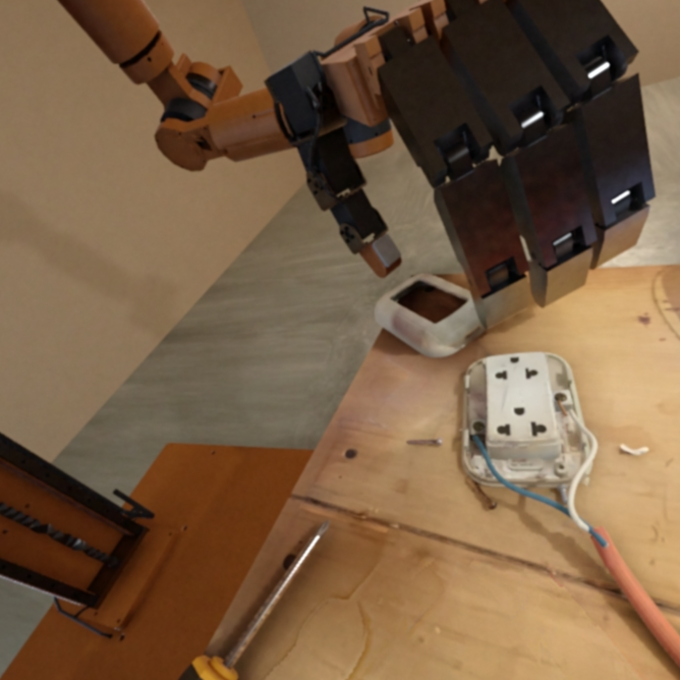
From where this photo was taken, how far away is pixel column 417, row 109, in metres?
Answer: The camera is 0.199 metres from pixel column 417, row 109.
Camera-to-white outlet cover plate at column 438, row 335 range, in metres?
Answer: Depth: 0.274 metres.
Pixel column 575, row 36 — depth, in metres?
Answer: Close to 0.187 metres.
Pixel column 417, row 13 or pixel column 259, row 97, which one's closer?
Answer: That's pixel column 417, row 13.
